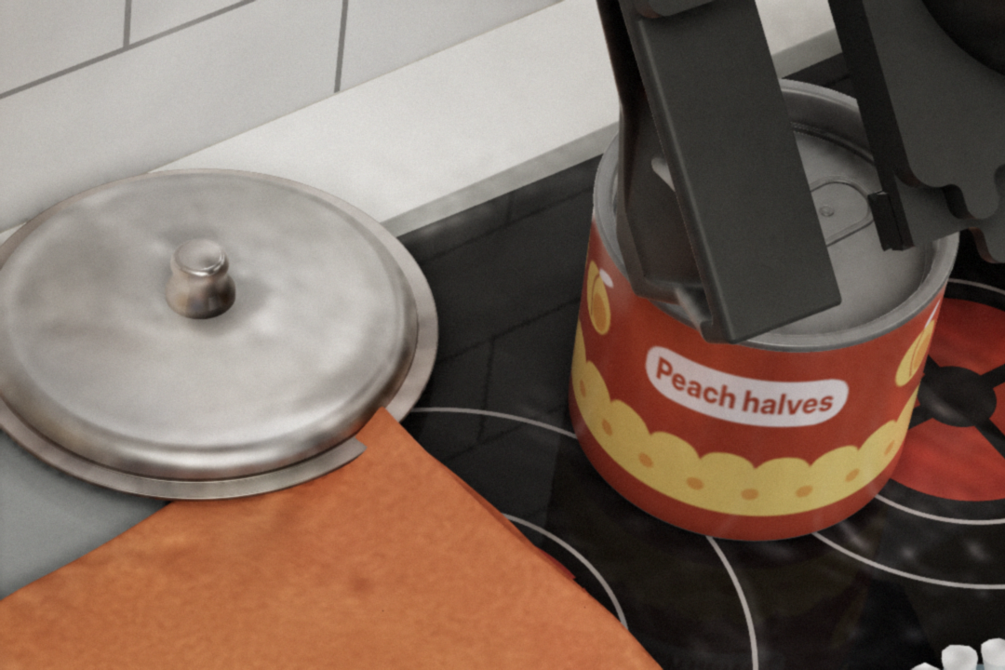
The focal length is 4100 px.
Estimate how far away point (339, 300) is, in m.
0.76
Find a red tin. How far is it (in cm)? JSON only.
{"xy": [784, 459], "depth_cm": 72.9}
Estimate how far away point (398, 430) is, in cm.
74.4
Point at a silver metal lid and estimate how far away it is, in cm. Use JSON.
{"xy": [291, 297], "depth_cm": 75.8}
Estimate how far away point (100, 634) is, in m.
0.71
